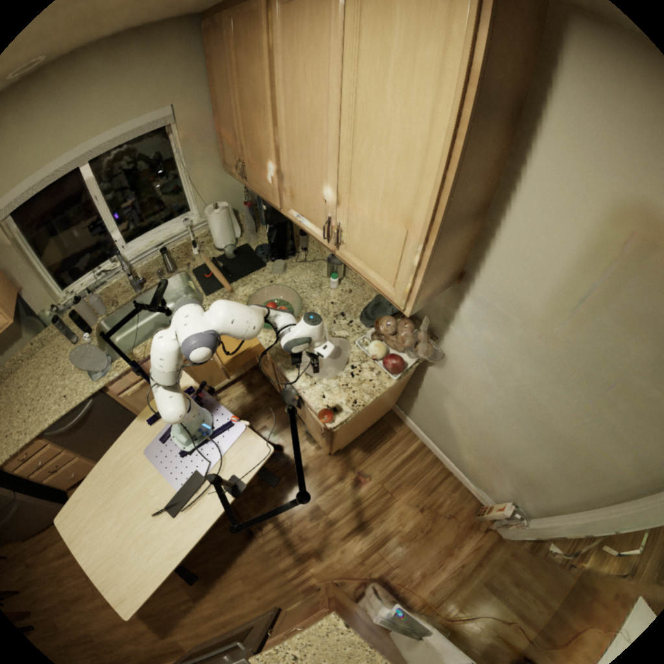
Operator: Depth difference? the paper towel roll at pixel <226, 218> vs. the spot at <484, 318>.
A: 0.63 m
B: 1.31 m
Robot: A
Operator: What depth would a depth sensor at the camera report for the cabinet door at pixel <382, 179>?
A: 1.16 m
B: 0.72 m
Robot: B
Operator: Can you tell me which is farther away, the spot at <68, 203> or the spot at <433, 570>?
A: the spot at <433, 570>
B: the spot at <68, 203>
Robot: A
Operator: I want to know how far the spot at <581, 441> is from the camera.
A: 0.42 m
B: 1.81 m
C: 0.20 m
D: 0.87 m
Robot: D
